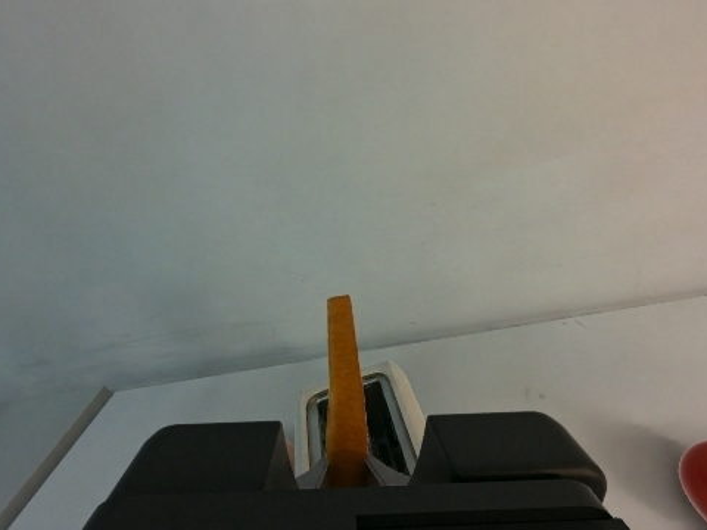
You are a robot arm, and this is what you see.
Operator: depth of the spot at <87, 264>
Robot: around 52.1cm
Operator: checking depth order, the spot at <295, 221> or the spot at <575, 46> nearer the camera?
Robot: the spot at <575, 46>
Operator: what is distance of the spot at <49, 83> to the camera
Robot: around 36.9cm
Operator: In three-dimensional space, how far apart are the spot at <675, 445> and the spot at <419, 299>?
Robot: around 32.4cm
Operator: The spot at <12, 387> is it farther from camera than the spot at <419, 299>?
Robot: yep
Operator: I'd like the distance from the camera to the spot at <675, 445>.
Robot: around 34.9cm
